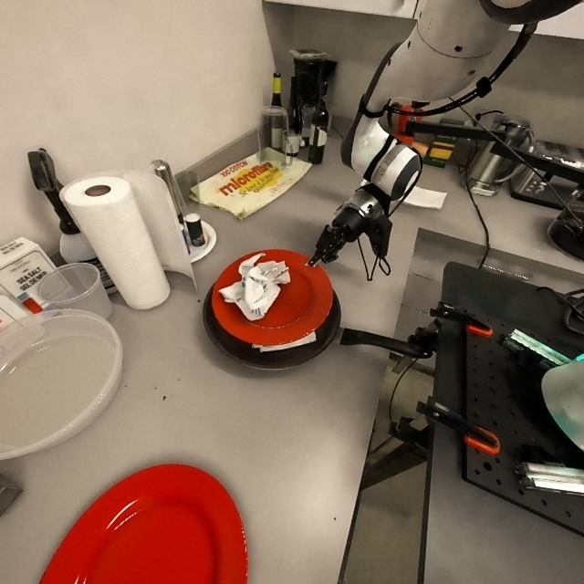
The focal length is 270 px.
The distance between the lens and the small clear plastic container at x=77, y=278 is 62.2 centimetres.
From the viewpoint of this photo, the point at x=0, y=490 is 39.4 centimetres away.
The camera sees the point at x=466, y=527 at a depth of 32.1 centimetres.
